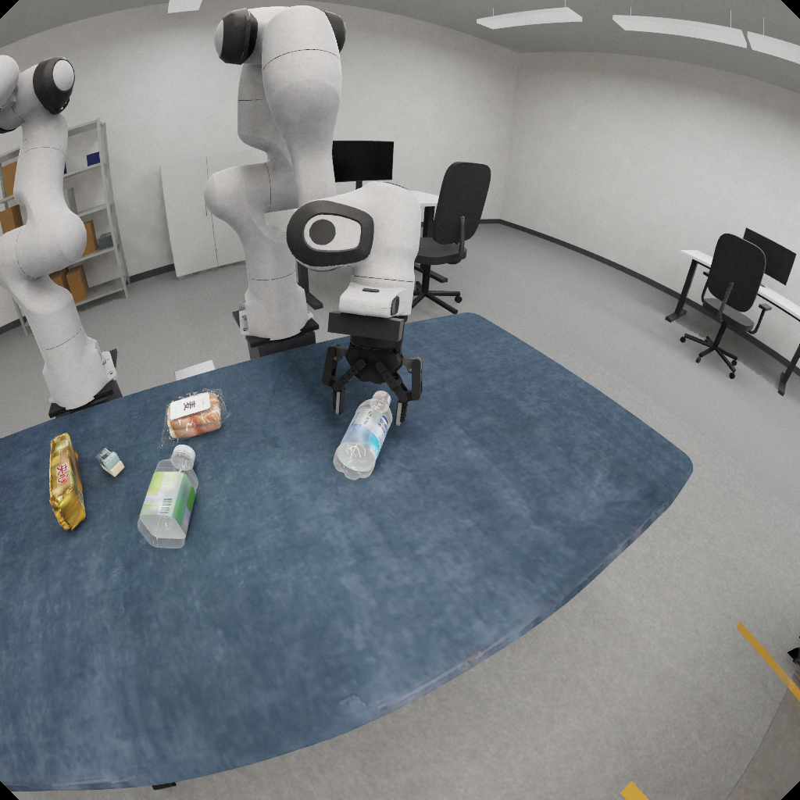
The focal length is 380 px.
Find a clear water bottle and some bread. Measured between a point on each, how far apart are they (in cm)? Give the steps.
Clear water bottle: pixel (362, 462), depth ≈ 49.5 cm
Bread: pixel (181, 424), depth ≈ 54.5 cm
Offset in the image plane ≈ 30.6 cm
Depth offset = 54.5 - 49.5 = 5.0 cm
Total distance = √(offset in the image plane² + depth offset²) = √(30.6² + 5.0²) = 31.0 cm
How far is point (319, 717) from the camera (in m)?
0.276
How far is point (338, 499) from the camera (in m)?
0.500
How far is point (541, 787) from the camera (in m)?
0.595
